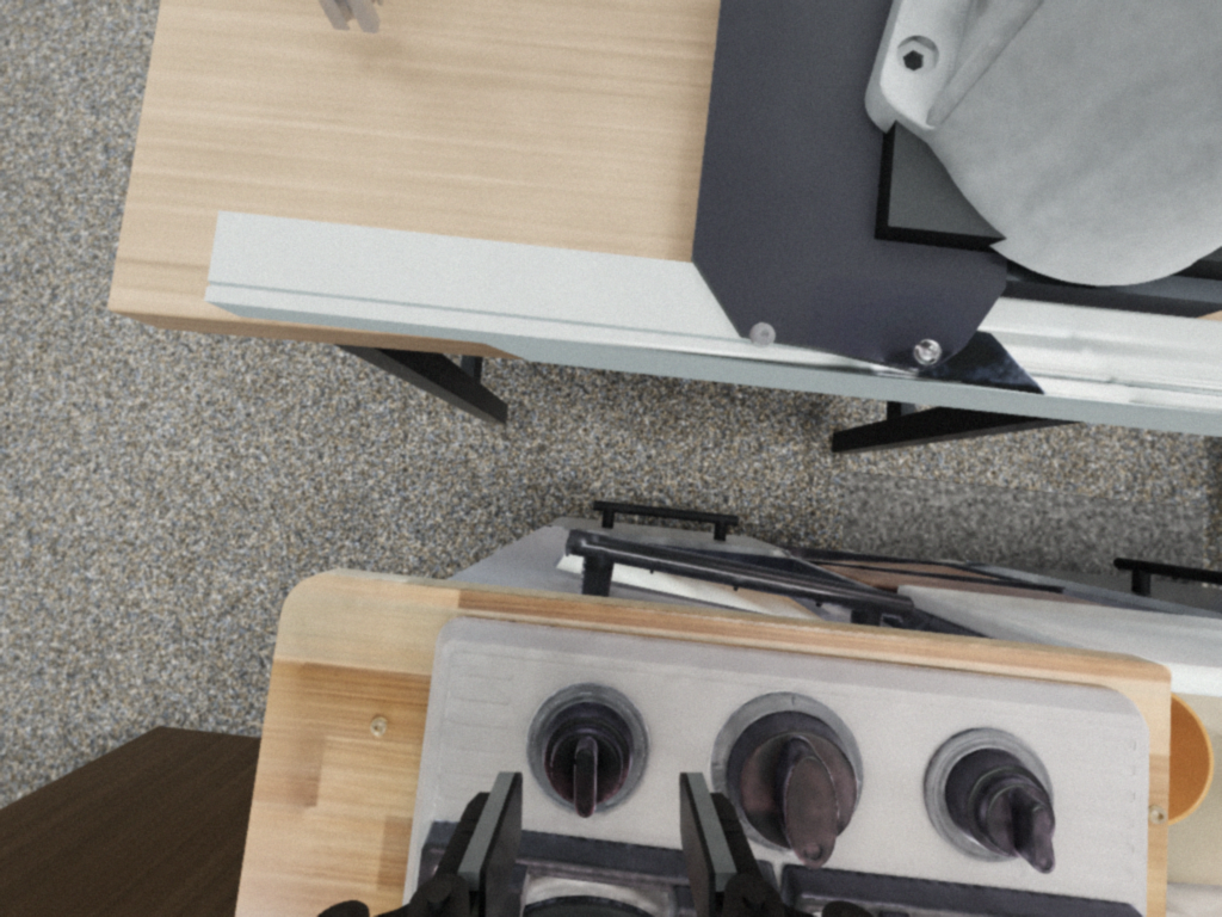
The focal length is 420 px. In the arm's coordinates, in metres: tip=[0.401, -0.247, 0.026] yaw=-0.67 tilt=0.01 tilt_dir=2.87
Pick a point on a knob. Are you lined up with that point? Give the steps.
Knob: at (571, 739)
Going straight down, the gripper lands at: (602, 757)
Gap right in the image ≈ -0.011 m
Gap up in the image ≈ 0.006 m
Image right, in the arm's axes = (cos(yaw), sin(yaw)) = (cos(-0.67), sin(-0.67)) = (0.784, -0.621)
Image up, in the arm's axes = (-sin(yaw), cos(yaw)) = (0.621, 0.784)
Move = gap right * image right + gap up * image up = -0.011 * (0.784, -0.621) + 0.006 * (0.621, 0.784) = (-0.005, 0.012) m
Goal = tip + move = (0.401, -0.247) + (-0.005, 0.012) = (0.396, -0.235) m
Distance to move = sqrt((-0.005)^2 + 0.012^2) = 0.013 m
Lined up (within 0.02 m)? 0.013 < 0.02, so yes
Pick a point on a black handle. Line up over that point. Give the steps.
Black handle: at (611, 508)
Going straight down, the gripper lands at: (602, 757)
Gap right in the image ≈ 0.002 m
Gap up in the image ≈ 0.070 m
Image right, in the arm's axes = (cos(yaw), sin(yaw)) = (cos(-0.67), sin(-0.67)) = (0.784, -0.621)
Image up, in the arm's axes = (-sin(yaw), cos(yaw)) = (0.621, 0.784)
Move = gap right * image right + gap up * image up = 0.002 * (0.784, -0.621) + 0.070 * (0.621, 0.784) = (0.045, 0.054) m
Goal = tip + move = (0.401, -0.247) + (0.045, 0.054) = (0.446, -0.193) m
Distance to move = sqrt(0.045^2 + 0.054^2) = 0.070 m
Lined up before moving (within 0.02 m)? 0.070 >= 0.02, so no
